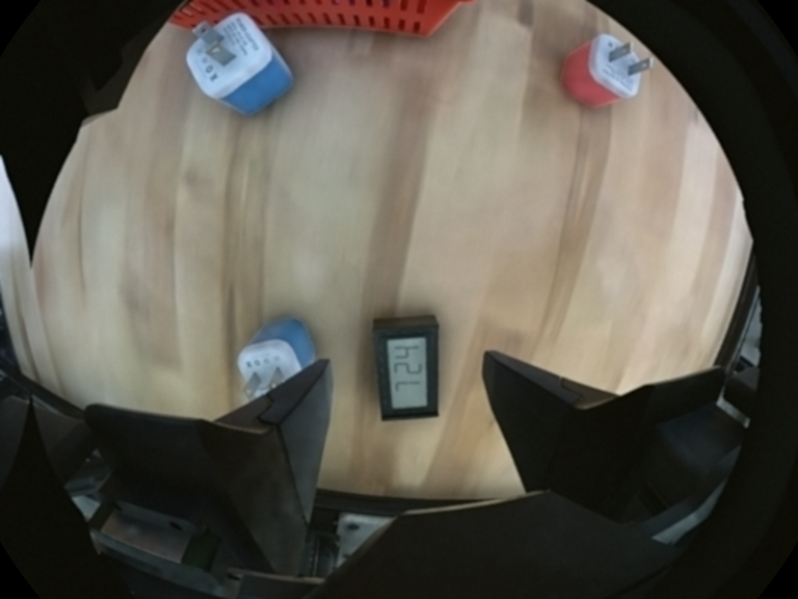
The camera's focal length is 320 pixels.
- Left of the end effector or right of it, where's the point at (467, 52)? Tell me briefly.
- Right, no doubt.
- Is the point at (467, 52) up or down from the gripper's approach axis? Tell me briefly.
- Move the gripper up.
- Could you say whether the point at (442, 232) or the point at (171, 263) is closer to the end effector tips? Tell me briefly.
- The point at (442, 232), it's closer.
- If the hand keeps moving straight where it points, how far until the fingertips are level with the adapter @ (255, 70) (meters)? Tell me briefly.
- 0.020 m from the fingertips.
